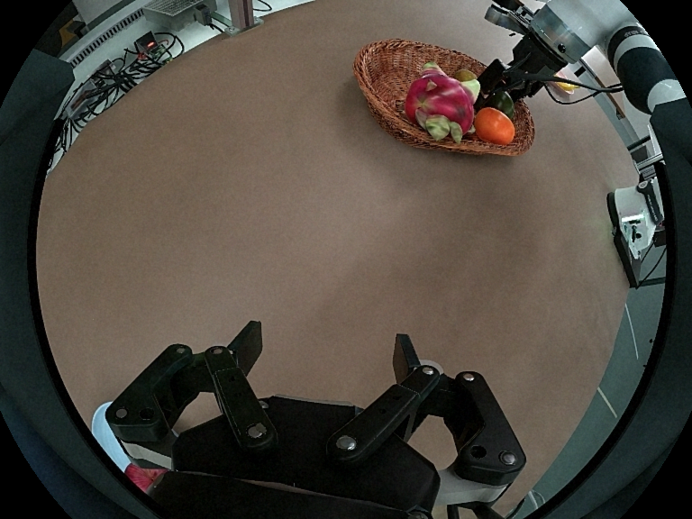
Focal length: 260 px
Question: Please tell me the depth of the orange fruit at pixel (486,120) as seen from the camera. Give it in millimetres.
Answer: 328 mm.

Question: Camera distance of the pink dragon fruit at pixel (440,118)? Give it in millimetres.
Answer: 273 mm.

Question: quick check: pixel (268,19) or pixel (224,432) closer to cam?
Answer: Pixel (224,432).

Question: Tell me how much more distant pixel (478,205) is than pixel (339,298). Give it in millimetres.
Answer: 58 mm.

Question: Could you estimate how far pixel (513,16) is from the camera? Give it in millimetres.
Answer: 201 mm.

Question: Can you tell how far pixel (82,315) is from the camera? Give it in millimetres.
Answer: 245 mm.

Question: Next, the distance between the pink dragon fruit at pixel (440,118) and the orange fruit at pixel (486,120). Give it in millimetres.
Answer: 127 mm.

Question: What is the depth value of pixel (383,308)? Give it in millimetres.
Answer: 322 mm.

